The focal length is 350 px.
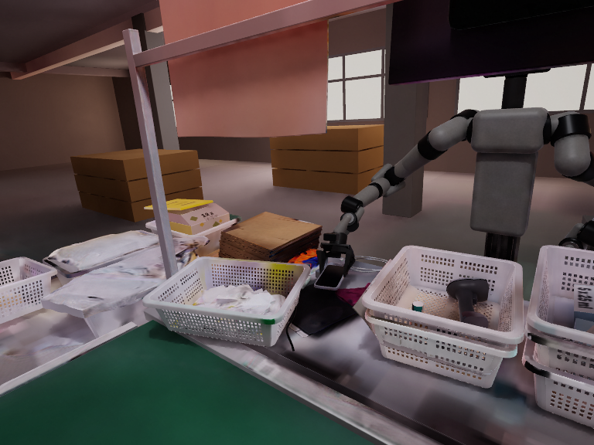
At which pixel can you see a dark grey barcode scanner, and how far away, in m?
(462, 292), 0.931 m

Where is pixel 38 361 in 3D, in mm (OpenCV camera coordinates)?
(-737, 398, 998)

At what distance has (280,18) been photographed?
643mm

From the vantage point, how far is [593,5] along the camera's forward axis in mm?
416

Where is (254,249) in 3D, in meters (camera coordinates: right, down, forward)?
(-0.147, 0.095, 1.219)

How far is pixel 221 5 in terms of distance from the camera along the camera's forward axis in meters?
0.756

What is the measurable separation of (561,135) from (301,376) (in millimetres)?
987

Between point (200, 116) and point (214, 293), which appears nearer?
point (200, 116)

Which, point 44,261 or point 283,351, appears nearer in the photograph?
point 283,351

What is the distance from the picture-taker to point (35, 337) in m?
1.113

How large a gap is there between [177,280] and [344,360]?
550 millimetres

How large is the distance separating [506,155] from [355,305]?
2.439ft

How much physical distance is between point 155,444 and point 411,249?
0.813 metres

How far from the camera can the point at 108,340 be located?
1016 mm

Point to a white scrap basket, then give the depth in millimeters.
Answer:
[204,272], 1180 millimeters

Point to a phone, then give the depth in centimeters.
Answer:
(332, 273), 116.1 centimeters

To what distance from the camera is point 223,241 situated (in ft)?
4.556

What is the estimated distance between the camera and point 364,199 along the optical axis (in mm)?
1255

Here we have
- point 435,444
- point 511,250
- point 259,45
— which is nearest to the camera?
point 435,444

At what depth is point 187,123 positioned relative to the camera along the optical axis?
933 mm
